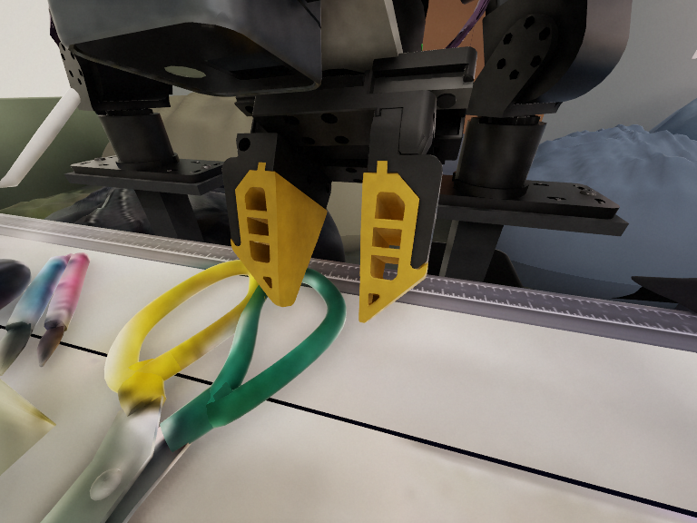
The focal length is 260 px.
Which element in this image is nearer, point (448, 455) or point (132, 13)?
point (132, 13)

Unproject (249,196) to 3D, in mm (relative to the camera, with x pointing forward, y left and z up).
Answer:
(114, 44, 28)

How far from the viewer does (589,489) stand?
8.7 cm

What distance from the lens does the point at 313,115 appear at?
0.10 meters

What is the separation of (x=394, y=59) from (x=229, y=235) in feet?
1.56

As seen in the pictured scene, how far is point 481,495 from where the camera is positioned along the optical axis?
8.6 cm

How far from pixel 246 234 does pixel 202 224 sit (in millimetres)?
495

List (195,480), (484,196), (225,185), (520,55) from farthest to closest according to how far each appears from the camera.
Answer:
1. (484,196)
2. (520,55)
3. (225,185)
4. (195,480)

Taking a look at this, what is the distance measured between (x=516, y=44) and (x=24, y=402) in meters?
0.31

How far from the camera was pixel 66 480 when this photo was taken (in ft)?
0.29

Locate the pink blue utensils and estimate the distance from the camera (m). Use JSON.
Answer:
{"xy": [60, 270], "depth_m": 0.184}

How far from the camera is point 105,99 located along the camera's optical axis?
274mm

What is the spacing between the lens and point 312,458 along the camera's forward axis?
0.310ft

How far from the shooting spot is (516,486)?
8.8 cm

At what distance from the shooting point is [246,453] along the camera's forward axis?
96mm

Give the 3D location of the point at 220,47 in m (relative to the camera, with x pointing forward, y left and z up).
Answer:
(0.050, 0.025, 0.041)

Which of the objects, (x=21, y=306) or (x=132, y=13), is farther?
(x=21, y=306)

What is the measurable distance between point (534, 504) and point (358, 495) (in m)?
0.06
